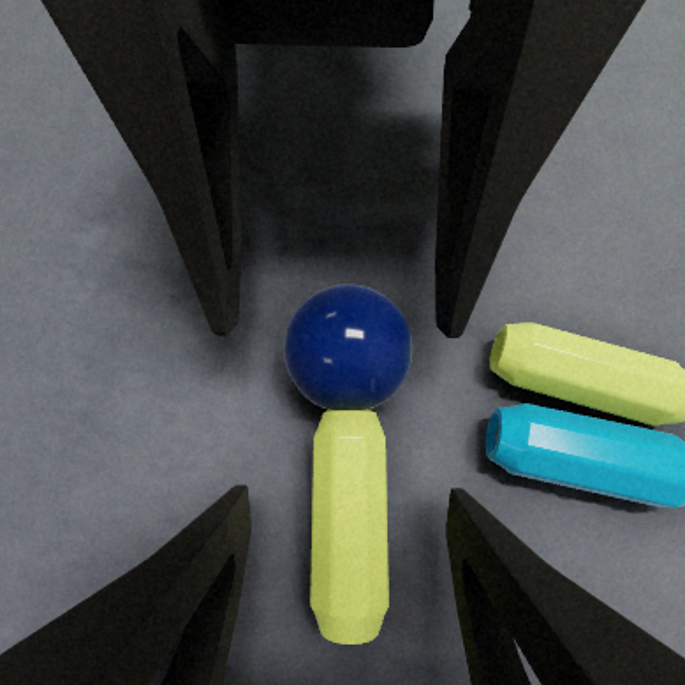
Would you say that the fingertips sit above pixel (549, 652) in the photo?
Yes.
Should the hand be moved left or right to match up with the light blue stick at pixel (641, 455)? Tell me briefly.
Right for the light blue stick at pixel (641, 455).
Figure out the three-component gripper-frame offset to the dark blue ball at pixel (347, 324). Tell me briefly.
Should be 0.1 centimetres left, 4.1 centimetres up and 1.4 centimetres forward.
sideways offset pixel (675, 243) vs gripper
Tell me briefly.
Maybe 10.9 centimetres right.
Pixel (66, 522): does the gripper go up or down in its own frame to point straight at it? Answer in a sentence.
For pointing at pixel (66, 522), the required vertical shift in the gripper's frame is down.
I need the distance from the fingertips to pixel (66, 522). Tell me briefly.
About 8.0 centimetres.
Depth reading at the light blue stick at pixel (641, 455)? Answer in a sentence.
The depth is 10.5 centimetres.
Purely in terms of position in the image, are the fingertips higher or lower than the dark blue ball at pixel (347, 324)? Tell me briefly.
The fingertips are lower in the image.
